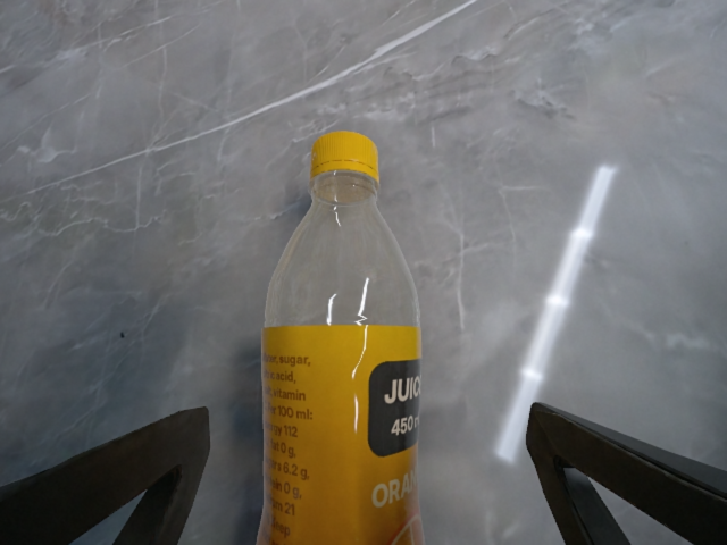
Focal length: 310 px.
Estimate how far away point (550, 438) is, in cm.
7.4
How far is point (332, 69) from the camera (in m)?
0.18
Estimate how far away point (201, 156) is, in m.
0.18
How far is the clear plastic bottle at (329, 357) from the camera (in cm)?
10.5
